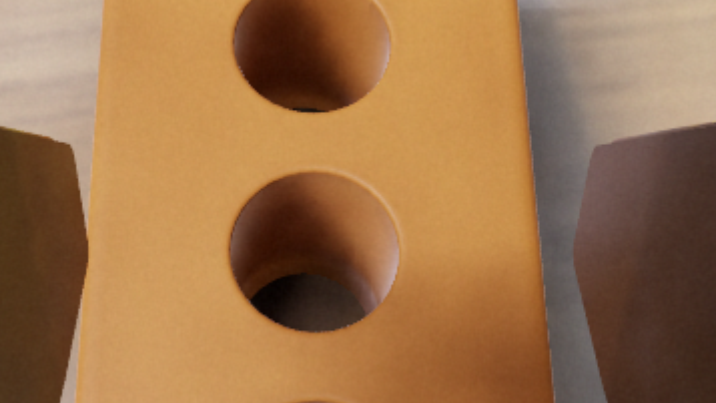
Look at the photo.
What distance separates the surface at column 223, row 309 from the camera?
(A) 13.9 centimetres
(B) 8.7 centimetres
(A)
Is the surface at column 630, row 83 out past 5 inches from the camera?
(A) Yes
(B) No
(A)
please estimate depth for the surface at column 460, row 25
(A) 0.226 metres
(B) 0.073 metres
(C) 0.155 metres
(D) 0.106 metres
(C)
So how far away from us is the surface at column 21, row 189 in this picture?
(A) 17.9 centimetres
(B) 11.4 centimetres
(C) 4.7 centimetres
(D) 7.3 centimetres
(D)
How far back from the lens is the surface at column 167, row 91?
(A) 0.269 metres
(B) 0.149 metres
(B)
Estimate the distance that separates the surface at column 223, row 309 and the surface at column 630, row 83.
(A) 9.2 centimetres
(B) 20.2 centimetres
(A)
